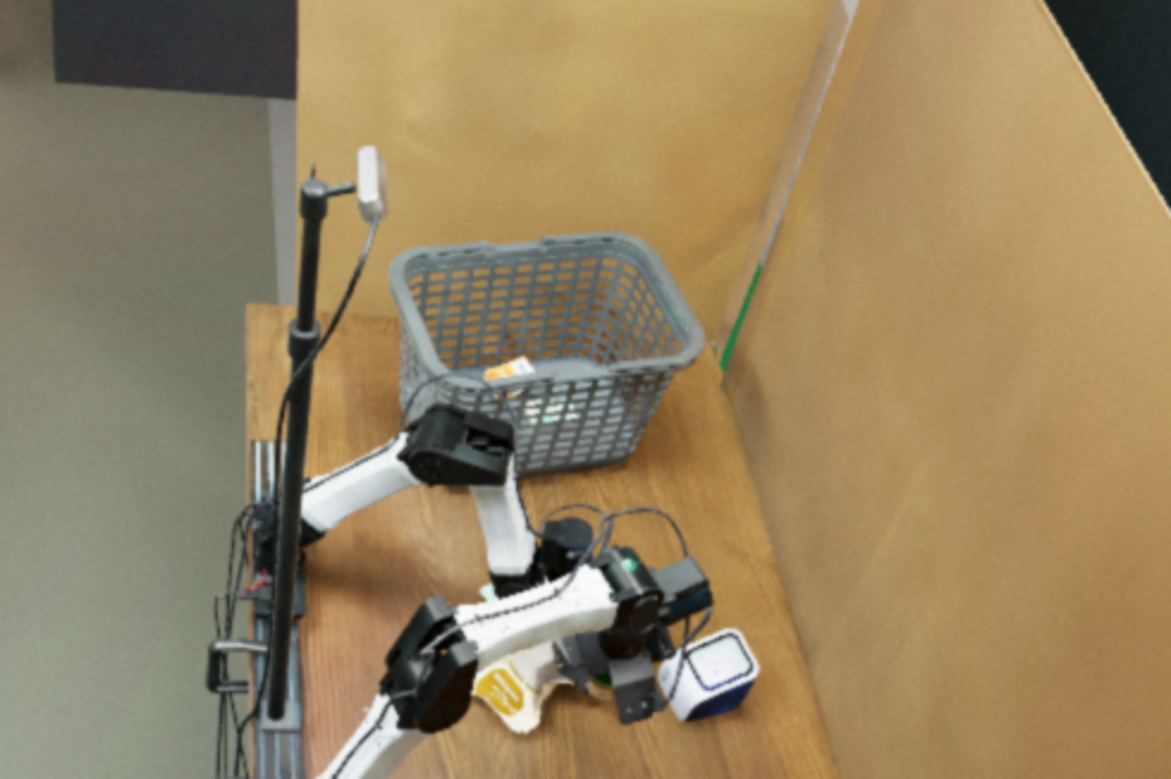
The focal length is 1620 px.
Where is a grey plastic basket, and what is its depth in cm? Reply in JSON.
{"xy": [593, 443], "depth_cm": 249.4}
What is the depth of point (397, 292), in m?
2.359
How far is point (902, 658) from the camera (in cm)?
207.9
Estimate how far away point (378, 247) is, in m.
2.631
